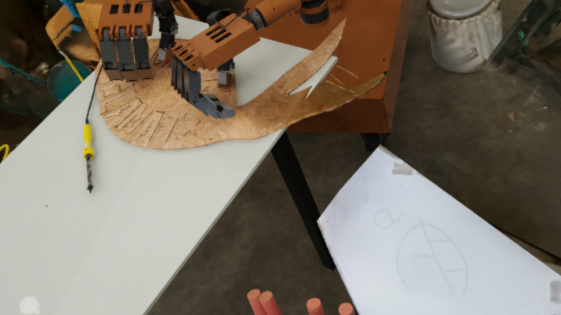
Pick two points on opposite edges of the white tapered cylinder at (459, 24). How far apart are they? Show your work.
Actual size ≈ 23.5 cm
Edges: (429, 26), (501, 22)
Size in pixels = √((501 - 429)² + (26 - 22)²) = 72 px
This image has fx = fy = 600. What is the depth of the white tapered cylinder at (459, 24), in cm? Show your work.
Distance = focal length · actual size / size in pixels = 600 · 23.5 / 72 = 195.8 cm
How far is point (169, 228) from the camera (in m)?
1.143
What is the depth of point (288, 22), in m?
2.074
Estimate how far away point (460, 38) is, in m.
2.002
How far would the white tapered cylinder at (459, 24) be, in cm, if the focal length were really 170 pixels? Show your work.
Distance = focal length · actual size / size in pixels = 170 · 23.5 / 72 = 55.5 cm
